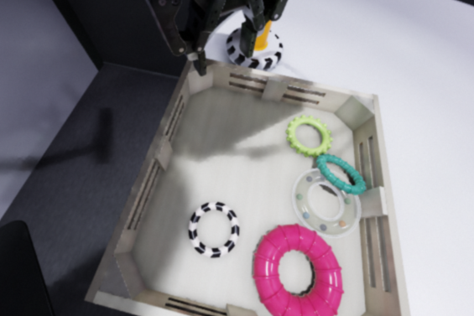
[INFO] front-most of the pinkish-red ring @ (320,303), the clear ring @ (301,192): the pinkish-red ring
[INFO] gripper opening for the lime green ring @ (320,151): 2.6 inches
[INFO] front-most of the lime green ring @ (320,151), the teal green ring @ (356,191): the teal green ring
